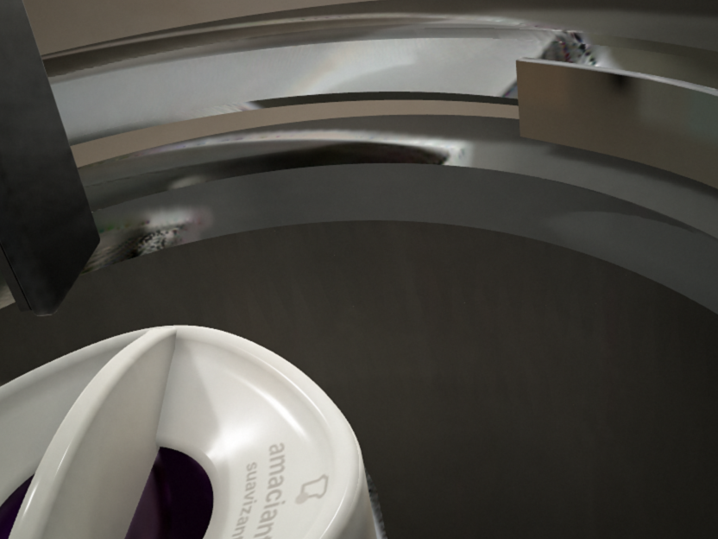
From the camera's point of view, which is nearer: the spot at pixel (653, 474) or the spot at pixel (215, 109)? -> The spot at pixel (215, 109)
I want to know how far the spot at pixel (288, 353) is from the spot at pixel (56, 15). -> About 24.4 cm
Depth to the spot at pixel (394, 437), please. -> About 50.8 cm
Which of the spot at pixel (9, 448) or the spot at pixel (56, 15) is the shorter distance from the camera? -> The spot at pixel (9, 448)
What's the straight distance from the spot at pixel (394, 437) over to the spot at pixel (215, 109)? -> About 24.8 cm
